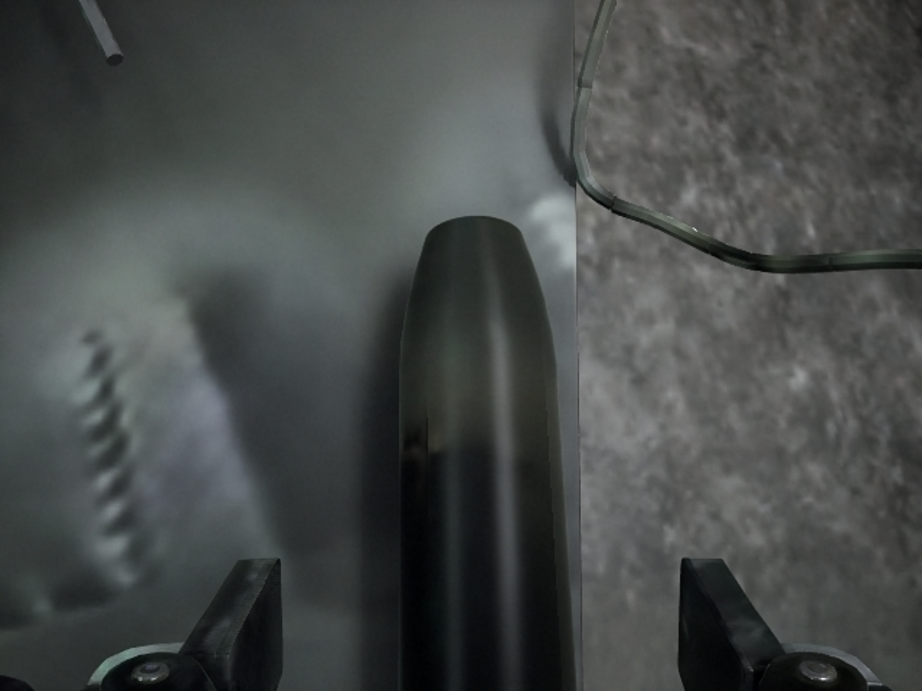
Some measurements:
Question: Self-check: in my camera frame, up or down to aim at the black cylinder at (x=458, y=403)?
Answer: Up

Question: I'm aiming for the spot at pixel (x=33, y=514): left or right from here?
Answer: Left

Question: What left/right and up/down correction puts the spot at pixel (x=376, y=75) dead ahead of the jaws, in inches? No need to be exact. Spell it out.
Answer: Left: one inch / up: four inches

Question: On which side, left or right, of the fingers is the spot at pixel (x=10, y=131)?
Answer: Left

Question: What depth does the camera see the black cylinder at (x=458, y=403) at, in inches? No need to be exact. Spell it out.
Answer: Nine inches

Question: My camera shows the spot at pixel (x=10, y=131); should I move up or down in this frame to point straight at it?
Answer: Up

Question: Would a 1.9 inches advance of the TCP along its approach vector fall short of the spot at pixel (x=10, y=131)? True or false?
Answer: True

